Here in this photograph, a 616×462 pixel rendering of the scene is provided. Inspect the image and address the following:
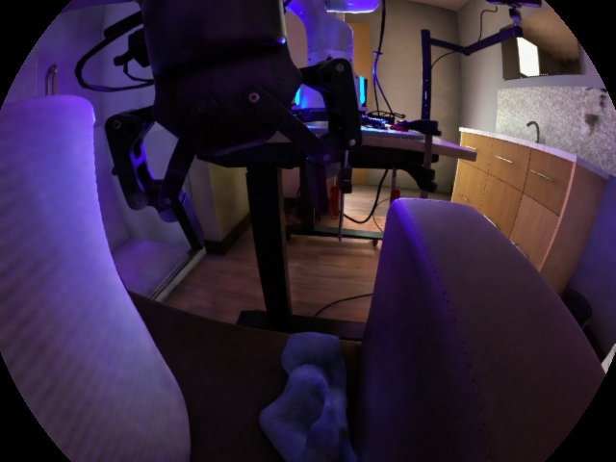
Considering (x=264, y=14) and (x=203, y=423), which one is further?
(x=203, y=423)

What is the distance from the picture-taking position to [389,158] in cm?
43.4

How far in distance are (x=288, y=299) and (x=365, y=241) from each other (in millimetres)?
922

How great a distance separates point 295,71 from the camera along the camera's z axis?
0.328ft

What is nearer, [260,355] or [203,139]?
[203,139]

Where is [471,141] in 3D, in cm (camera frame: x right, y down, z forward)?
(131.1, -72.3, 140.4)

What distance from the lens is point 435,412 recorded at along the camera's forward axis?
5.5cm

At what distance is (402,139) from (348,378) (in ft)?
1.393

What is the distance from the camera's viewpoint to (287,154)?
45.3cm

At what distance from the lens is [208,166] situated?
109.3 centimetres

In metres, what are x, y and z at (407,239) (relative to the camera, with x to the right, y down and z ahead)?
(0.068, 0.006, 0.145)

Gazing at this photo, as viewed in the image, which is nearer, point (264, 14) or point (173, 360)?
point (264, 14)

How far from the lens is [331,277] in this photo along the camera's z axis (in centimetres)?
117.2

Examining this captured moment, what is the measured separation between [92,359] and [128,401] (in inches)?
1.84

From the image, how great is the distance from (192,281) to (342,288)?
0.803 m

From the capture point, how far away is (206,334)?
13.15 inches

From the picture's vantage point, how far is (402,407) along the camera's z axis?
84 millimetres

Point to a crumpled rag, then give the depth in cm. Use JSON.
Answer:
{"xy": [311, 355], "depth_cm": 25.3}
